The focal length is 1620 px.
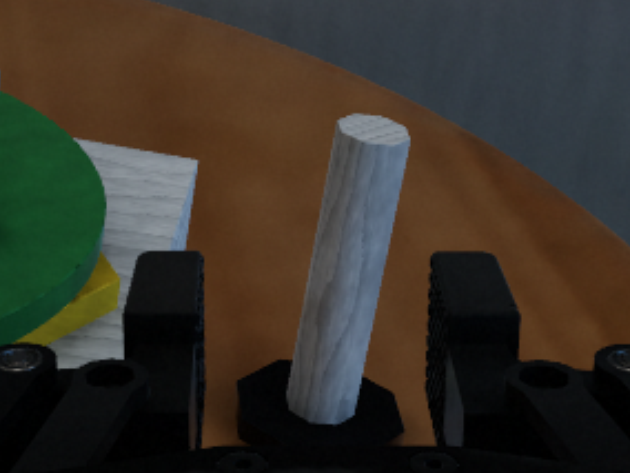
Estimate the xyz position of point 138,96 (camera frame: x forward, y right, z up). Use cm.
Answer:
(56.7, -6.2, 4.9)

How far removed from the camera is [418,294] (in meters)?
0.47

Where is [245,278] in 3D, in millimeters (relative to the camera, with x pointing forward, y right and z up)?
(461, -20, -12)

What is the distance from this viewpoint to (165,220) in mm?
300

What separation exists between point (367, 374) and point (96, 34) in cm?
24.1

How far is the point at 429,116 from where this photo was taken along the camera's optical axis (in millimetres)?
596

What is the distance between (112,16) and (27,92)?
3.58 inches

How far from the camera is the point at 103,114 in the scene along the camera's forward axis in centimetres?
54.8

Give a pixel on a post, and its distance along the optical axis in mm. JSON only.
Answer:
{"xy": [373, 174], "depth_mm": 360}

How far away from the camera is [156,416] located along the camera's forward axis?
0.16m

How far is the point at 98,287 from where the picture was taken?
10.30 inches

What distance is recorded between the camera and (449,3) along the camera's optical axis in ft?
2.23

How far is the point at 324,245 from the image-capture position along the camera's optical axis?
1.219 feet
